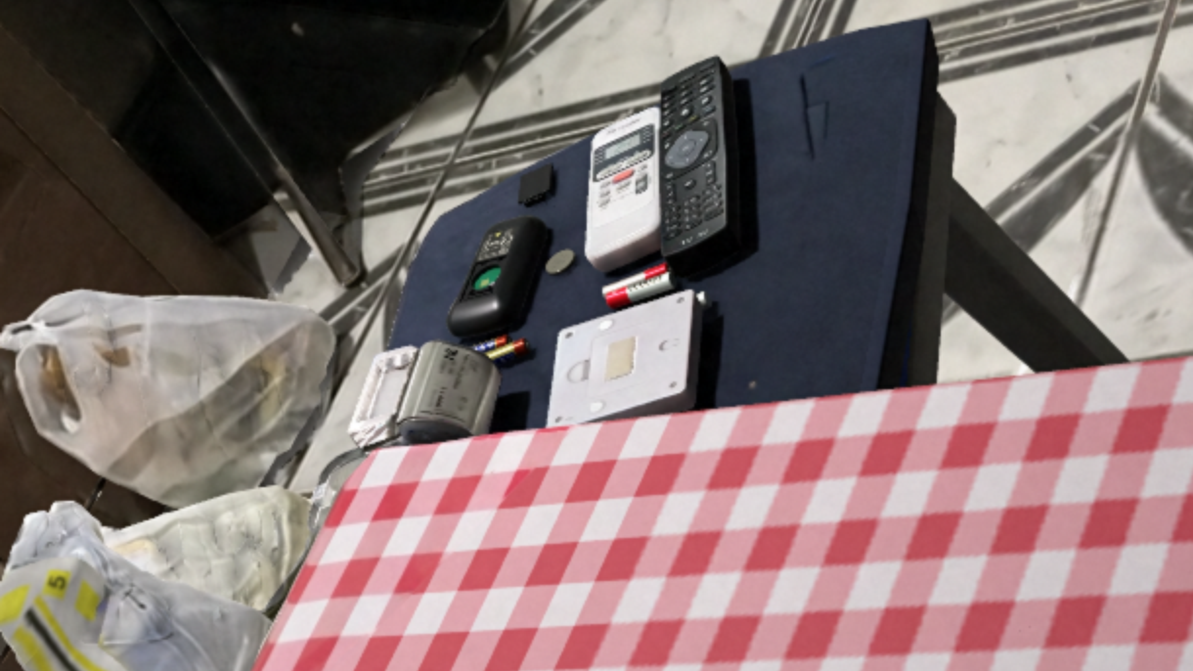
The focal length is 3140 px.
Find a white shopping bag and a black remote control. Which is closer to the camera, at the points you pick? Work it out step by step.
White shopping bag: pixel (225, 366), depth ≈ 302.5 cm
Black remote control: pixel (706, 188), depth ≈ 183.4 cm
Comparison: 183.4 < 302.5
Answer: black remote control
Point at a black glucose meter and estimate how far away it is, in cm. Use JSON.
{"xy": [515, 257], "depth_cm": 189.3}
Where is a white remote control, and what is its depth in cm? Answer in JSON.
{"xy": [636, 177], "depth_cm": 189.1}
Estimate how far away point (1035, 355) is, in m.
1.997
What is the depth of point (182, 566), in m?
2.853
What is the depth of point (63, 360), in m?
2.916
